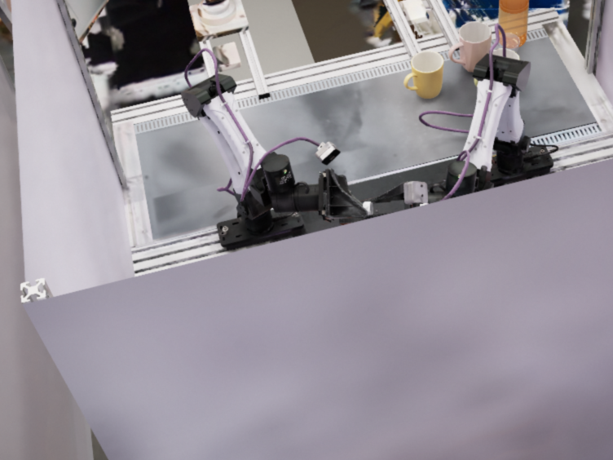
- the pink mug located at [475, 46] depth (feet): 8.8
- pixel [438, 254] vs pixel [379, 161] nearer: pixel [438, 254]
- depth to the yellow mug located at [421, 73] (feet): 8.7
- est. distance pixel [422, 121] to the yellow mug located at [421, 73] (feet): 0.5
